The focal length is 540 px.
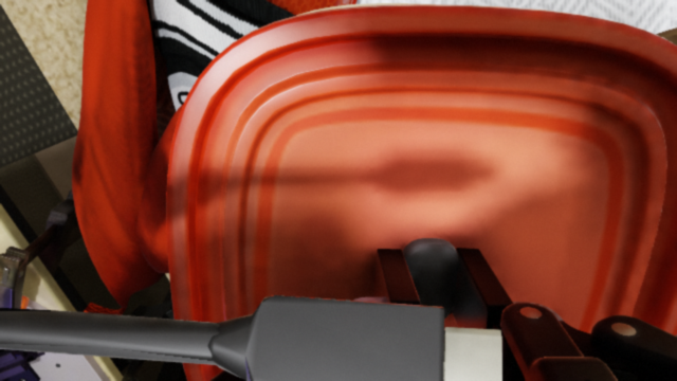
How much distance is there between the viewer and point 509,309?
12.3 centimetres

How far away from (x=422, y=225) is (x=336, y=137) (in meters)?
0.038

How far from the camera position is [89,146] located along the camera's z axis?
18.07 inches

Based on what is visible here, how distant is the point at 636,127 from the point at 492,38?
0.159 feet

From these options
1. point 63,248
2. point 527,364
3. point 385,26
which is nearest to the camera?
point 527,364

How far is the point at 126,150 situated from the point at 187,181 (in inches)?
12.67

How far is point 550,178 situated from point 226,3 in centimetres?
35.3

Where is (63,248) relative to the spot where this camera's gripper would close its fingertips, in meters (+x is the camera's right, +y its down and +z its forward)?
(-0.324, 0.034, 0.417)

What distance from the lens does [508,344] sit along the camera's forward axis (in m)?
0.121

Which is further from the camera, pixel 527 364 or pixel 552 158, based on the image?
pixel 552 158

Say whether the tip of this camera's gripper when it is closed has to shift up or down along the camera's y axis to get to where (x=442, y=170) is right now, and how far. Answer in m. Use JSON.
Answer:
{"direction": "up", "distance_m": 0.034}

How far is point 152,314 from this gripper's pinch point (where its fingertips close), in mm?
572

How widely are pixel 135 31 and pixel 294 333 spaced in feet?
1.340

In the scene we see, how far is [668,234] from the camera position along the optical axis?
0.541ft

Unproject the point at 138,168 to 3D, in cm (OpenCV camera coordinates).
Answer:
(-16.6, -1.8, 44.6)

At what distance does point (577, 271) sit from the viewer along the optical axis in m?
0.169

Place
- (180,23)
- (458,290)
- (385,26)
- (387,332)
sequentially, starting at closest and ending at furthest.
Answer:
(387,332) < (385,26) < (458,290) < (180,23)

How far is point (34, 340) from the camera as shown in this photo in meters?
0.069

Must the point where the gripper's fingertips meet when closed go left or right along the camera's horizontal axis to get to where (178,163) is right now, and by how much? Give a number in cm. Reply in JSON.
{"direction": "left", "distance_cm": 7.0}

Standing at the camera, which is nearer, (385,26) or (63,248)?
(385,26)

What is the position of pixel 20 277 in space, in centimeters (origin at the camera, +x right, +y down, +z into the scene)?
(-28.9, 7.9, 49.0)

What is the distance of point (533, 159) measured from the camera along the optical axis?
15.4cm

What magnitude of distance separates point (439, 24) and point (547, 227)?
0.230 ft

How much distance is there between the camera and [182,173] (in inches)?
5.80

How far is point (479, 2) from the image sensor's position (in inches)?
18.24

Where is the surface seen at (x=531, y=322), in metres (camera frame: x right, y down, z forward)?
(0.042, 0.029, 0.117)
